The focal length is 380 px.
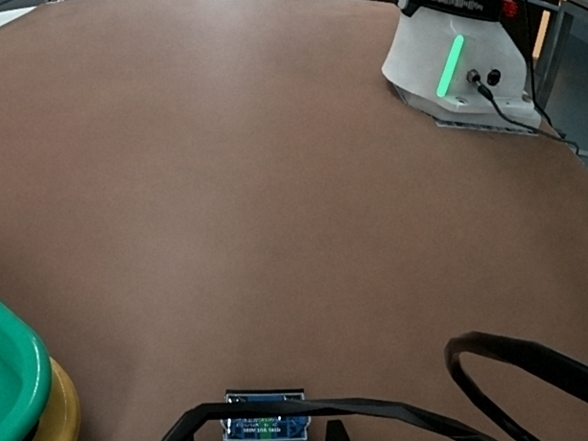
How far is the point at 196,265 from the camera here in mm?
242

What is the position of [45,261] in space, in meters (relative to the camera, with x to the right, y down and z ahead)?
(-0.171, 0.034, 0.224)

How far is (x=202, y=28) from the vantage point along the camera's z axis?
63.7 centimetres

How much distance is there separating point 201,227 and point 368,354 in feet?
0.47

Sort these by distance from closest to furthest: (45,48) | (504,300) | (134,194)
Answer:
(504,300), (134,194), (45,48)

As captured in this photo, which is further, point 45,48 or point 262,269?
point 45,48

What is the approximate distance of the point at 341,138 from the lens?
0.37m

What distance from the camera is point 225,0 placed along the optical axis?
0.85 meters

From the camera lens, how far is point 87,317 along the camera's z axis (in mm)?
200

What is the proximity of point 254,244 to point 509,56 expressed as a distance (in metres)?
0.39

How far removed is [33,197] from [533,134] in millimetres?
572

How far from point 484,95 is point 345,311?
30.7cm

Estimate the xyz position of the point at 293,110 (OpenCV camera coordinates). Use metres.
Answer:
(0.000, -0.121, 0.406)

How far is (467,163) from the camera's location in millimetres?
359

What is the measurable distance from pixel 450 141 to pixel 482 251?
0.16 metres

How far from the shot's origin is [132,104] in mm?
395

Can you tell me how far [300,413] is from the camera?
0.10 m

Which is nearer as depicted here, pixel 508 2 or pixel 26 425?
pixel 26 425

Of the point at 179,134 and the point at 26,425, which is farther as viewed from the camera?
the point at 179,134

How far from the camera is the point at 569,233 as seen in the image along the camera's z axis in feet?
0.96

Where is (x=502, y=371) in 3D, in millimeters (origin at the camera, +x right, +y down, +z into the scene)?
(129, 95, 199)

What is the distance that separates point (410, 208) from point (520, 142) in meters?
0.23

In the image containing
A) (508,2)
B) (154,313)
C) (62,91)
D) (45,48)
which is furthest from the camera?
(45,48)
